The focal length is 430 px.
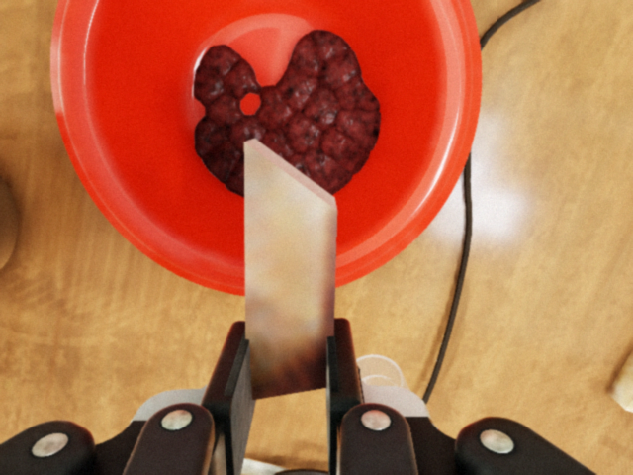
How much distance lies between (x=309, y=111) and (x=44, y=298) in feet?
0.534

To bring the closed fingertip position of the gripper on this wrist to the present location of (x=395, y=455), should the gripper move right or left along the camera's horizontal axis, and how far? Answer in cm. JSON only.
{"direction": "right", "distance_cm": 1.9}

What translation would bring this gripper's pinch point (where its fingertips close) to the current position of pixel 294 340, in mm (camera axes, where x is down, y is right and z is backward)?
(-7, 1, 15)

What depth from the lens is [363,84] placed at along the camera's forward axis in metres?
0.182

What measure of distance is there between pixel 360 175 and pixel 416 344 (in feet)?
0.318

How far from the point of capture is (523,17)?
7.27 inches

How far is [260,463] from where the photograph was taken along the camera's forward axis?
0.770ft

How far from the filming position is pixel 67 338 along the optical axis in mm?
225

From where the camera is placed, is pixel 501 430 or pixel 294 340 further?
pixel 294 340

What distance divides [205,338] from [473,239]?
0.472 feet

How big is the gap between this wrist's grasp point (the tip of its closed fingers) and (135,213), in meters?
0.081

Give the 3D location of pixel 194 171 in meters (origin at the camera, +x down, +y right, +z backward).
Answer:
(-0.028, -0.053, -0.188)

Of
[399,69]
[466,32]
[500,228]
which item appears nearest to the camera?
[466,32]

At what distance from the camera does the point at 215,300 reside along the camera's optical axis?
21.9 centimetres

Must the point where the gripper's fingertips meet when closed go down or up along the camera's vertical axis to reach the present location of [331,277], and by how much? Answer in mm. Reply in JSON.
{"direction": "up", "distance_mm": 23}

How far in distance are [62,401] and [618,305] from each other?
0.967ft

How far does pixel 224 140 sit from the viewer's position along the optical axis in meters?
0.189

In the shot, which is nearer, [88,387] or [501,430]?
[501,430]

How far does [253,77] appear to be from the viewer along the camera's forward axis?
0.598 feet

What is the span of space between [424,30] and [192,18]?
0.092 metres

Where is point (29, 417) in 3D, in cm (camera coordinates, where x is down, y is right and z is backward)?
(9.8, -15.7, -23.7)

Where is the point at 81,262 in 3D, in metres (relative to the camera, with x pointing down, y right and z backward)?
(0.012, -0.116, -0.214)

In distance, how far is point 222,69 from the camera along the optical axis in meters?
0.181

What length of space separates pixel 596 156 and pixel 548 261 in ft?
0.174

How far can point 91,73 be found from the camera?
0.485ft

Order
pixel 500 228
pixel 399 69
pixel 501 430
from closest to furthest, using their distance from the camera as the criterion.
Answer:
pixel 501 430 → pixel 399 69 → pixel 500 228

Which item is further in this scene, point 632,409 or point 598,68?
point 632,409
